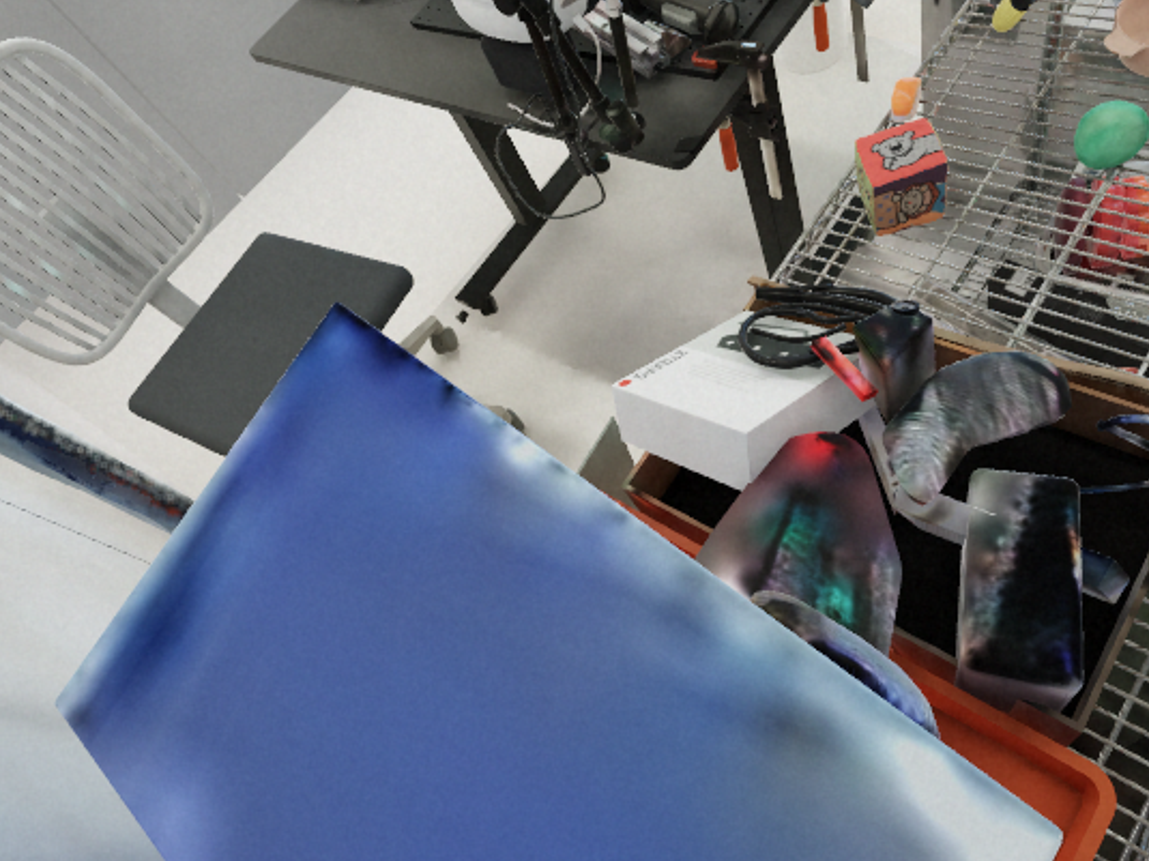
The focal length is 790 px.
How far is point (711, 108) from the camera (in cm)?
102.1
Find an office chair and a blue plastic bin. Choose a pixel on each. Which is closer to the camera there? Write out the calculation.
Office chair: pixel (293, 288), depth ≈ 156.4 cm
Blue plastic bin: pixel (578, 823), depth ≈ 22.3 cm
Comparison: 22.3 < 156.4
Answer: blue plastic bin
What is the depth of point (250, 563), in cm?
28.4
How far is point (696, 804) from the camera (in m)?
0.215
